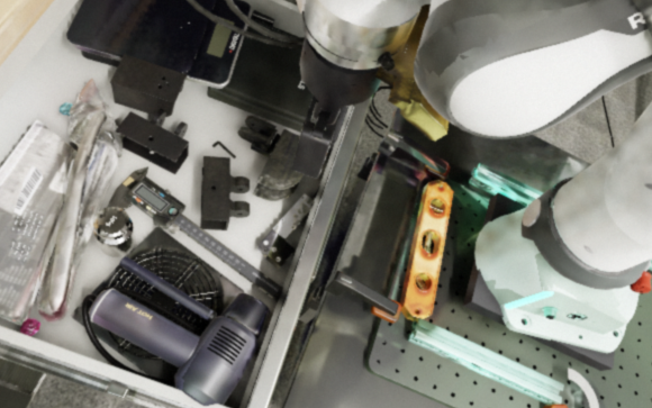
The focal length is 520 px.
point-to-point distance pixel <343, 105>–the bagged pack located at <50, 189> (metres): 0.328
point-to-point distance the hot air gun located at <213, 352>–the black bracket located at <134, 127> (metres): 0.273
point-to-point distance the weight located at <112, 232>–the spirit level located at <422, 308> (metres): 0.375
